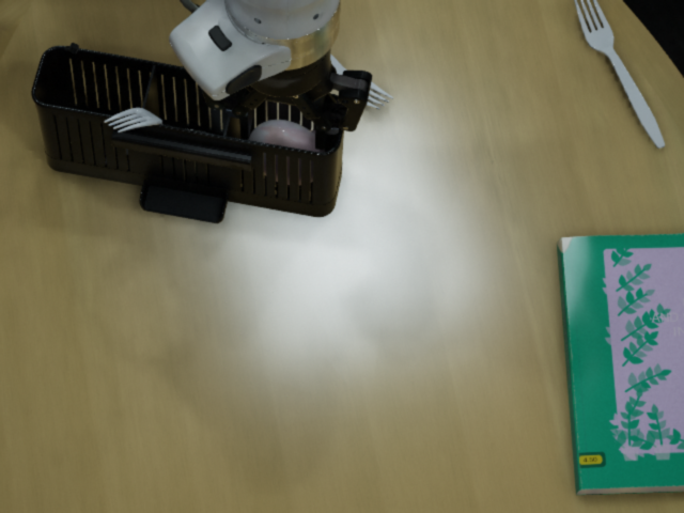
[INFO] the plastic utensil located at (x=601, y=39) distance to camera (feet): 7.1
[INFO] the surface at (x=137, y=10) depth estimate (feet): 7.2
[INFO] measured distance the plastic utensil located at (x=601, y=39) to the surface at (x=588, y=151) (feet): 0.4
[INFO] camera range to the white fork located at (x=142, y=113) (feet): 6.5
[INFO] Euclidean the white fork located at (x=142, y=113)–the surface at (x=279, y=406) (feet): 0.9
